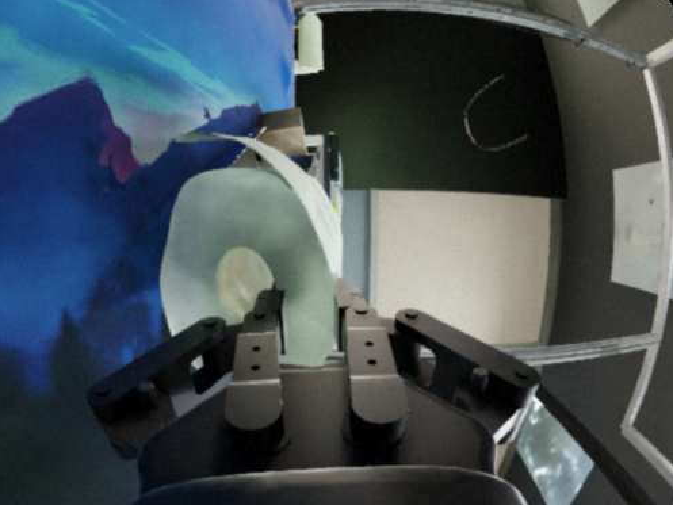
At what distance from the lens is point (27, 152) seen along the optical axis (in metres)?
0.08

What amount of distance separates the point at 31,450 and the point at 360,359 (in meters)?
0.15

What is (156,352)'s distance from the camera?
0.08 metres

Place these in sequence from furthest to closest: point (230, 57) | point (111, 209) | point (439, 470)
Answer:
point (230, 57), point (111, 209), point (439, 470)

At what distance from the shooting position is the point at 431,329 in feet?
0.33

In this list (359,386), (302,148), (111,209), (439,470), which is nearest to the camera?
(439,470)

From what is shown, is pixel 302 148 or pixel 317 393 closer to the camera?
pixel 317 393

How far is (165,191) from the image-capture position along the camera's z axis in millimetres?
196

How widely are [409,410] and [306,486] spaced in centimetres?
5.0

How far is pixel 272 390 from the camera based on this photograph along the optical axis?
0.06 metres

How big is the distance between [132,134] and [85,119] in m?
0.04

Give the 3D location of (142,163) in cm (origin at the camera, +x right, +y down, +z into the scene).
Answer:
(-12.4, -5.9, 16.7)

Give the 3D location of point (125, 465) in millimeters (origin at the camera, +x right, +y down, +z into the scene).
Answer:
(-130, 138, 131)

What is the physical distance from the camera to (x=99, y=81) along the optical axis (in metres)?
0.12

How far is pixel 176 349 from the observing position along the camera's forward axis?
8.7 cm

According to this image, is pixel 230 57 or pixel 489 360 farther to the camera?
pixel 230 57

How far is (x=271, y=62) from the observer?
43.2 cm

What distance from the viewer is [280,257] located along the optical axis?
135 millimetres

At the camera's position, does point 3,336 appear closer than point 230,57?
Yes

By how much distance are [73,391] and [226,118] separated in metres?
0.28

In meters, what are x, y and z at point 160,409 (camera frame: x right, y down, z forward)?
(-0.048, 0.045, 0.069)

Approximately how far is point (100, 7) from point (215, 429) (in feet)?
0.70

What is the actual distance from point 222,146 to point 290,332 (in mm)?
223
